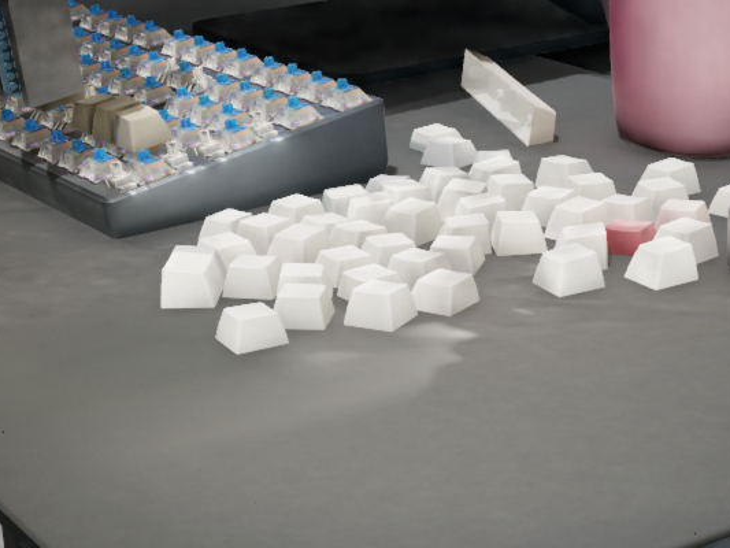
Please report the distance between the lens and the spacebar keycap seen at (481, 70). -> It's 37.7 inches away.
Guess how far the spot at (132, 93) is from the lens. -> It's roughly 34.5 inches from the lens.
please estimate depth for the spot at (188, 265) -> Roughly 27.1 inches from the viewpoint.
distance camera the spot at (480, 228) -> Roughly 28.4 inches.
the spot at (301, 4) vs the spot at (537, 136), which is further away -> The spot at (301, 4) is more distant.
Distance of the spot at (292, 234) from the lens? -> Estimated at 28.5 inches.
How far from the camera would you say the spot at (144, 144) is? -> 30.7 inches, roughly.
